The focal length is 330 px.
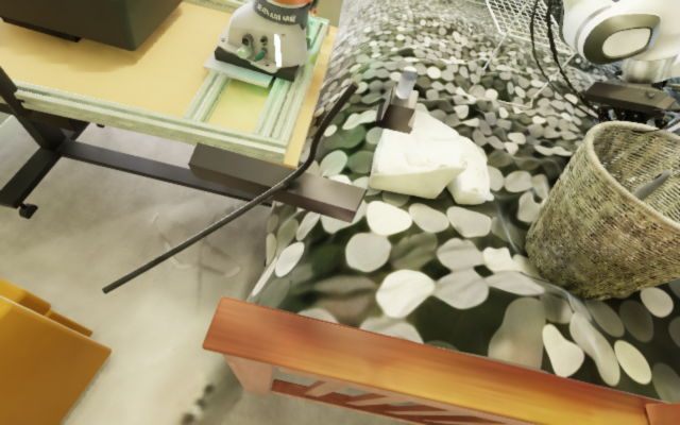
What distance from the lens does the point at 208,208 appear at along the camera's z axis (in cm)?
148.7

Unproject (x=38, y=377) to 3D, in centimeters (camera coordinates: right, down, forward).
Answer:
(-72.6, 39.8, 79.9)

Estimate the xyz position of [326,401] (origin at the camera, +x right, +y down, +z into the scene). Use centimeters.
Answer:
(-3.2, 45.4, 79.9)

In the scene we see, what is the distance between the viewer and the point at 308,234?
2.336 feet

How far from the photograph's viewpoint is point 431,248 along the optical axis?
65.4 centimetres

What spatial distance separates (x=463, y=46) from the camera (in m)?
1.125

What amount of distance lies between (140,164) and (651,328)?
5.511ft

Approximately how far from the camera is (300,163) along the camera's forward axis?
0.913m

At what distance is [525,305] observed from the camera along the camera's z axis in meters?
0.552

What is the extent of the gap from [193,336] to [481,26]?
1562 mm

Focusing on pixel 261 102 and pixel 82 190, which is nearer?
pixel 261 102

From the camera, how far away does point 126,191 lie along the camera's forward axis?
145.4cm

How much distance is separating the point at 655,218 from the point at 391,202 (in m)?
0.412

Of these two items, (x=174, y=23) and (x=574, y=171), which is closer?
(x=574, y=171)

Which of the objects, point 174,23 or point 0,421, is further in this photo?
point 174,23

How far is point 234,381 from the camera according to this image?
1.160m

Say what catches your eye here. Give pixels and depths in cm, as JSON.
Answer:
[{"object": "utensil", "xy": [643, 191], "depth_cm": 60.0}, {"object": "wicker basket", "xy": [587, 279], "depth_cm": 59.9}]

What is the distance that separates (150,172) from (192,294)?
538 millimetres
